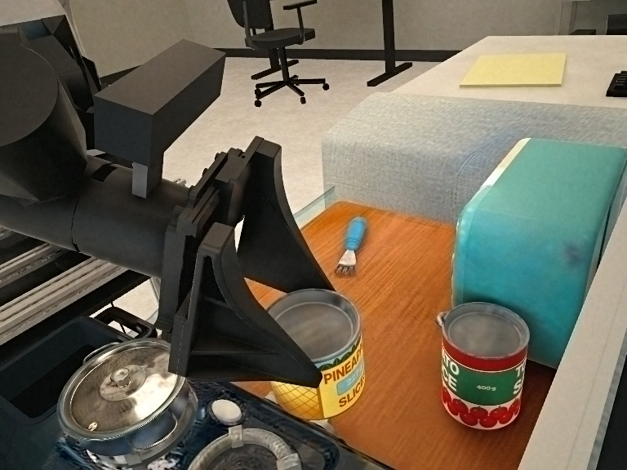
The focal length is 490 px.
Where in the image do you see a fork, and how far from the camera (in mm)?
[356, 232], 662 mm

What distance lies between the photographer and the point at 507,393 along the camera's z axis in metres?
0.381

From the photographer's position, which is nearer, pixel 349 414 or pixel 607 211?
pixel 607 211

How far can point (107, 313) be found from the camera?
21.63 inches

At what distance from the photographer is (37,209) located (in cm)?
26.5

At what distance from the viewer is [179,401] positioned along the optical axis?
376mm

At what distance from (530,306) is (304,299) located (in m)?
0.190

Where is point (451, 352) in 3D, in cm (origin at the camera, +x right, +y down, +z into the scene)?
(10.7, 9.2, 38.1)

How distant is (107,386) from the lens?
14.88 inches

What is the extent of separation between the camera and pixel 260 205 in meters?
0.311

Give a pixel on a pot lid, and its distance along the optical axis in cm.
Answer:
(112, 378), 37.2 cm

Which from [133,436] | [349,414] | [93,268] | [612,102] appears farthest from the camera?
[612,102]

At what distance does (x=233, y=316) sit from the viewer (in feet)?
0.863

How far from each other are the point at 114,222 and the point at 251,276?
0.111 metres

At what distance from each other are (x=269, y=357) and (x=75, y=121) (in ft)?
0.526

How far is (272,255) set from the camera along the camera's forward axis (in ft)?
1.089

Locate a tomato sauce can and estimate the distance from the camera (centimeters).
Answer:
(482, 334), 39.2 centimeters

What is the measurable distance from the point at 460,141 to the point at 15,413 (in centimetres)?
64.5

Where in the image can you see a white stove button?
(220, 406)

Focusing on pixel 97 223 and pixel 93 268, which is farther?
pixel 93 268

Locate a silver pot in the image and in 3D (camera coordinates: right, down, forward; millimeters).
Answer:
(155, 428), at (-116, 142, 359)

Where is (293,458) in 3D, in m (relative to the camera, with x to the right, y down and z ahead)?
(-0.014, 0.157, 0.344)
